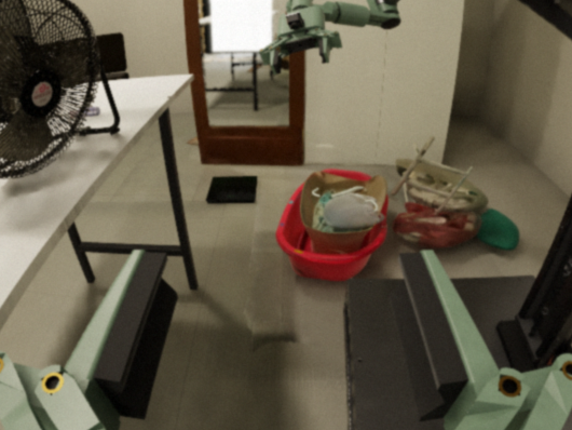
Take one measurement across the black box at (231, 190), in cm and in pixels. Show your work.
Actual size ≈ 26.3 cm
Edge pixels: (208, 190), (255, 190)
Apparent size = 255 − 208 = 47 px
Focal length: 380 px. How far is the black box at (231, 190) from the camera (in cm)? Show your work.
Distance from the camera = focal length × actual size / apparent size = 380 × 26.3 / 47 = 212.6 cm
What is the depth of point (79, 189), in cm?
51.0
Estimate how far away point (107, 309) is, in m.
0.10
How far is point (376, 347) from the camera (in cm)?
79.1
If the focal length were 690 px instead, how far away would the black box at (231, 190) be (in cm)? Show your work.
Distance from the camera = focal length × actual size / apparent size = 690 × 26.3 / 47 = 386.1 cm
